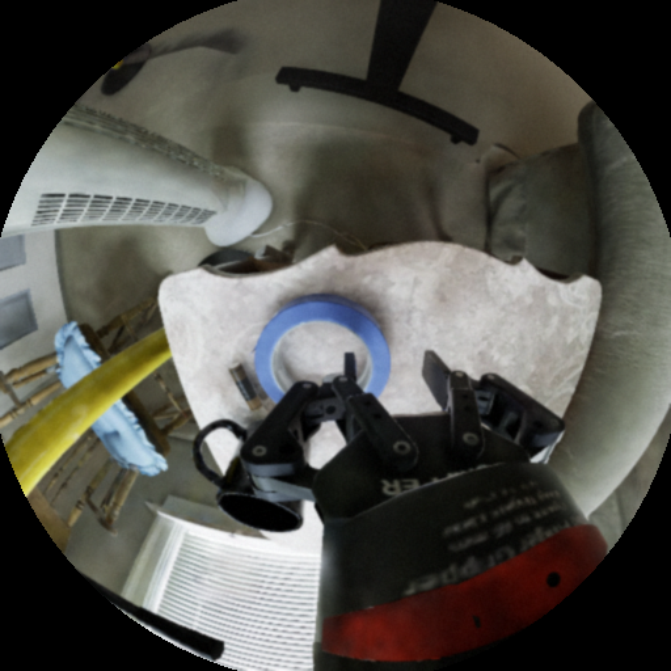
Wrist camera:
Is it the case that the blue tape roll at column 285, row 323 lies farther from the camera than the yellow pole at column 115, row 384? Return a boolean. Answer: False
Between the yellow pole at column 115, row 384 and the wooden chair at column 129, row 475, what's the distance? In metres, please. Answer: About 0.472 m.
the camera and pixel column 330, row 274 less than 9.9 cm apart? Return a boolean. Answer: False
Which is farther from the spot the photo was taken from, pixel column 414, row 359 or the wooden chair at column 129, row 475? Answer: Farther: the wooden chair at column 129, row 475
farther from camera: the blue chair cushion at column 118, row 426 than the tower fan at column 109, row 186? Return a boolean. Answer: True
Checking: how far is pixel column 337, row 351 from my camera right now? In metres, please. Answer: 0.208 m.
